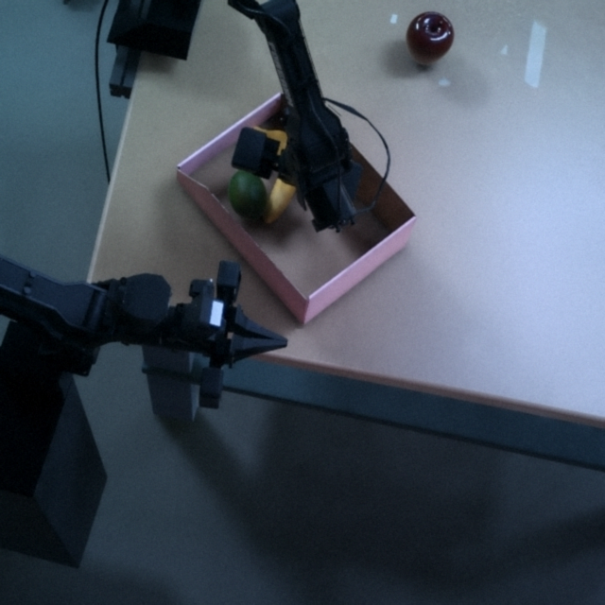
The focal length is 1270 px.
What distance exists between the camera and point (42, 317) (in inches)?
65.29

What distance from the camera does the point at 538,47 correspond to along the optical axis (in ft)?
6.862

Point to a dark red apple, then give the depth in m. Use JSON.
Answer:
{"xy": [435, 37], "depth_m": 1.993}

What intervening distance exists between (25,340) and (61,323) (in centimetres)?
22.6

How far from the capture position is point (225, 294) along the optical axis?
5.385ft

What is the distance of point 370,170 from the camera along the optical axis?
1.885 metres

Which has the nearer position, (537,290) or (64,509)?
(537,290)

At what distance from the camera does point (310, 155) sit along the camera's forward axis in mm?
1654

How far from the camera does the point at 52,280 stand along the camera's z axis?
1.594 meters

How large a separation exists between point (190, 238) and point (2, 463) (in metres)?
0.433

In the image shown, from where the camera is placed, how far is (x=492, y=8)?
2.111 metres

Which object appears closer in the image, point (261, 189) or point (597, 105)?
point (261, 189)

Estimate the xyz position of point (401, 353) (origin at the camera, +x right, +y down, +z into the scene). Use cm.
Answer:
(14.7, 7.5, 189.8)

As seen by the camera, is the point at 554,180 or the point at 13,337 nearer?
the point at 13,337

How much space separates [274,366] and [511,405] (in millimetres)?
688

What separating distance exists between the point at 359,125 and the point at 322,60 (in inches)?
5.04

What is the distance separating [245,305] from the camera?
75.06 inches

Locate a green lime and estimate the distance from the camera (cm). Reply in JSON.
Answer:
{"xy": [249, 194], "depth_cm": 190.1}

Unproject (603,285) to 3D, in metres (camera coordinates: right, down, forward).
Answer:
(0.463, -0.027, 1.957)
